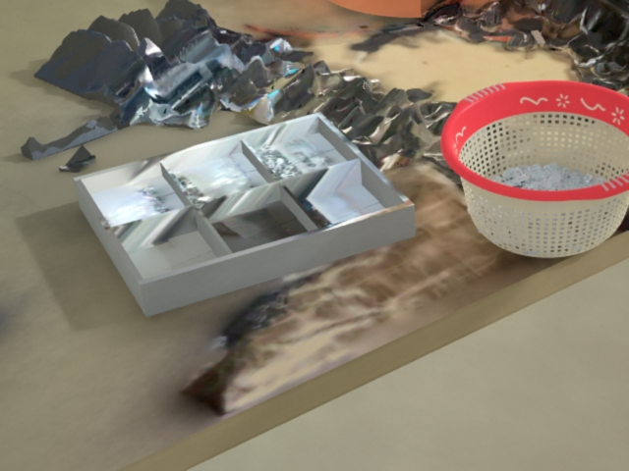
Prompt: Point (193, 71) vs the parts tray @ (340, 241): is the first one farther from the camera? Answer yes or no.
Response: yes

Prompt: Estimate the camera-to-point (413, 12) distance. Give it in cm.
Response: 121.8

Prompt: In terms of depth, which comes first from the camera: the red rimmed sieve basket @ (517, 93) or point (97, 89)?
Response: red rimmed sieve basket @ (517, 93)

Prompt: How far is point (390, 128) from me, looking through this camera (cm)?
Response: 103.2

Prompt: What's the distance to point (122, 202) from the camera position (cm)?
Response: 97.8

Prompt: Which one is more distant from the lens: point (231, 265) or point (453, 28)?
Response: point (453, 28)

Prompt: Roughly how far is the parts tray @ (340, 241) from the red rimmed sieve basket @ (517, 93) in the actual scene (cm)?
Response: 18.6

